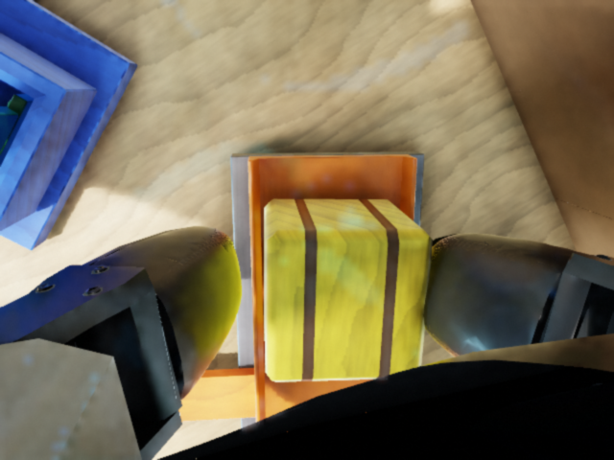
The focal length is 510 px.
> Report the depth value at the yellow block at (334, 290).
~8.8 centimetres
> The point at (343, 82): more than 25 centimetres from the lens or not?
no
> Depth-wise, the point at (572, 93) or the point at (175, 398): which comes first?
the point at (175, 398)
